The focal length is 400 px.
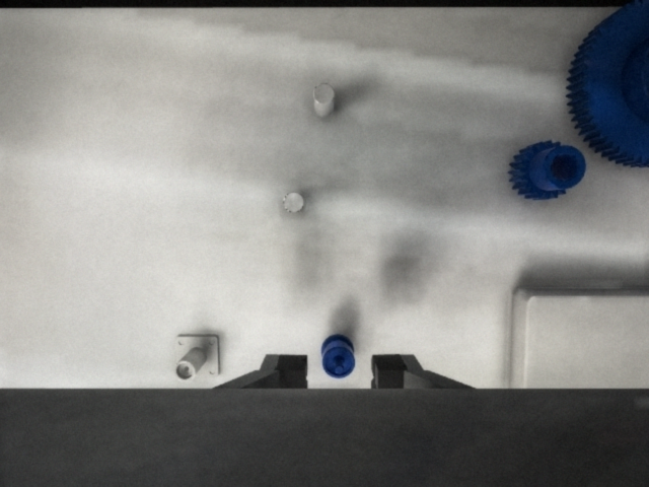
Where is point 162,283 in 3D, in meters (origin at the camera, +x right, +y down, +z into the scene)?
(-0.067, 0.017, 0.167)

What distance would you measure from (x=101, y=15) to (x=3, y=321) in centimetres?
13.1

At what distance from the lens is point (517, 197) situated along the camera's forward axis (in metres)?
0.164

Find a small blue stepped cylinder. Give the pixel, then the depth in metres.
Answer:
(338, 351), 0.155 metres

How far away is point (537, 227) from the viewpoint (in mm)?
165

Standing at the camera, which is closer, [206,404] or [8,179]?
[206,404]

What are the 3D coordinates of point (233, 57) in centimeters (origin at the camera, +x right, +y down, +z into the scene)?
(-3.6, -7.4, 15.9)

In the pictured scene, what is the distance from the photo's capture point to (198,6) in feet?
0.542

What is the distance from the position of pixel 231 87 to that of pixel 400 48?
68 mm

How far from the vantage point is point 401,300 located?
0.548ft

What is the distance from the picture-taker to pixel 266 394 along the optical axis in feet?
0.289

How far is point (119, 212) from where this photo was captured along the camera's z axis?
16.4 centimetres

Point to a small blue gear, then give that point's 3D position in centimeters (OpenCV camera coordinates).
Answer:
[531,170], at (7.7, -2.7, 15.0)

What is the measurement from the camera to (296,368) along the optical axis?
0.127m

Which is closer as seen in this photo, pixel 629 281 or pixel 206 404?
pixel 206 404

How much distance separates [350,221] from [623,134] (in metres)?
0.108

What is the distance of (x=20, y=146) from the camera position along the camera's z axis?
16.2cm

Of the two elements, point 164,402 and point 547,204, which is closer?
point 164,402

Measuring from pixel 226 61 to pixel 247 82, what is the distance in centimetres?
1.2
